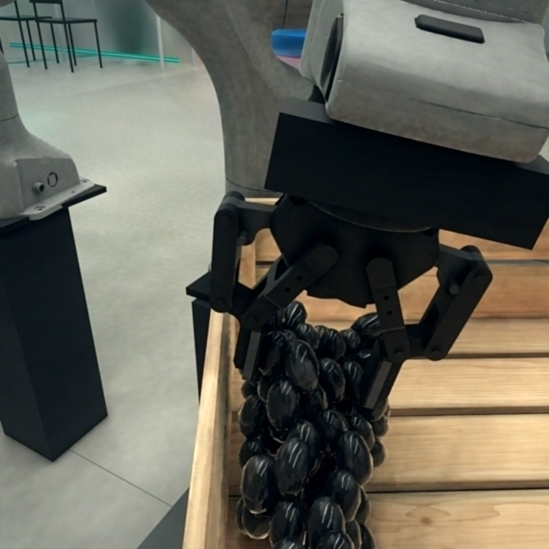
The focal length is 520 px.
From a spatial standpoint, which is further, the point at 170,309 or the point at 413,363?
the point at 170,309

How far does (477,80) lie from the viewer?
141mm

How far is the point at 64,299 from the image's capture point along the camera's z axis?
35.58 inches

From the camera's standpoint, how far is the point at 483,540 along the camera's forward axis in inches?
13.09

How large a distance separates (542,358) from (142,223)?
65.42 inches

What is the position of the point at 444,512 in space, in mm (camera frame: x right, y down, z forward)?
(114, 159, 350)

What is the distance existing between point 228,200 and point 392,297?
0.09m

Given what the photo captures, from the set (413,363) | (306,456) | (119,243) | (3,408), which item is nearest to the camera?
(306,456)

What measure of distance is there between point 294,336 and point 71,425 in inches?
32.45

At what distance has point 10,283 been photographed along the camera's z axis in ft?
2.63

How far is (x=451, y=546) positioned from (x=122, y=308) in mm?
1239

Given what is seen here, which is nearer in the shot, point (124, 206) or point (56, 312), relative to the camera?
point (56, 312)

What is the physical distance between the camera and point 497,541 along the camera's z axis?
1.089 ft

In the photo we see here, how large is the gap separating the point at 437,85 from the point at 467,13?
47mm

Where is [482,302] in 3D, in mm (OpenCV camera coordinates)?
(217, 29, 544)

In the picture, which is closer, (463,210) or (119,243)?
(463,210)

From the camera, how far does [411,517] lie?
0.35 m

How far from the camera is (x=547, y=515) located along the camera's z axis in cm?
34.9

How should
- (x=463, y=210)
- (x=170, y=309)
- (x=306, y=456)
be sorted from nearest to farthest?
(x=463, y=210), (x=306, y=456), (x=170, y=309)

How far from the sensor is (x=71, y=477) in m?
0.95

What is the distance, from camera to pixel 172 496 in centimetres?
92.0

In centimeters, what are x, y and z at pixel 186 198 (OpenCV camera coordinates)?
(-36.7, -31.9, 219.0)

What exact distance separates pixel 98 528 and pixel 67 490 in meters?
0.11
